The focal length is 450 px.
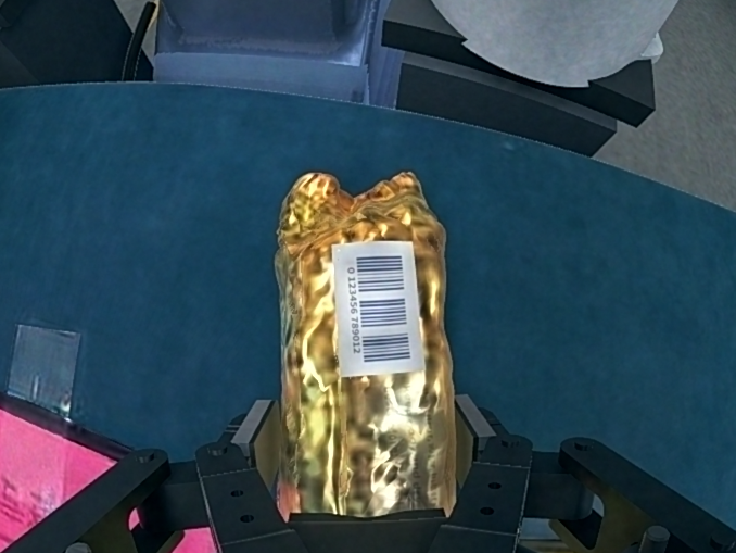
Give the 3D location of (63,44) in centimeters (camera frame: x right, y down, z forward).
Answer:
(-31.7, -24.8, 35.6)

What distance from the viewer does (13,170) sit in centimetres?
23.1

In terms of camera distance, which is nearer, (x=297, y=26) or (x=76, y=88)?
(x=76, y=88)

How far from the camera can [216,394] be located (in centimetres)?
20.3

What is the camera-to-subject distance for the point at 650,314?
0.708 ft

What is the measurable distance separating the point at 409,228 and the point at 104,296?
17.0cm

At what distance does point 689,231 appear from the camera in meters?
0.228

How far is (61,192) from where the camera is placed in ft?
0.743

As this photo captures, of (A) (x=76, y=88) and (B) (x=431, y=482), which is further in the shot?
(A) (x=76, y=88)

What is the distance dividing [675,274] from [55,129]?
0.395 m

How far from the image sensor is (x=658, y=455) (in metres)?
0.198

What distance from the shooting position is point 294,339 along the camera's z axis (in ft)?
0.421

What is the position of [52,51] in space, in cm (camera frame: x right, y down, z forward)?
(-32.1, -23.5, 34.5)

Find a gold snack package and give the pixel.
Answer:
[363,338]

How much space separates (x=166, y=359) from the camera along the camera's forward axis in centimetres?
20.6

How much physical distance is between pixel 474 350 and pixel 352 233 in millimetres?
103

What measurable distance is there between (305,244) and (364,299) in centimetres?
2.8

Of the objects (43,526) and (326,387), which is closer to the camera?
(43,526)
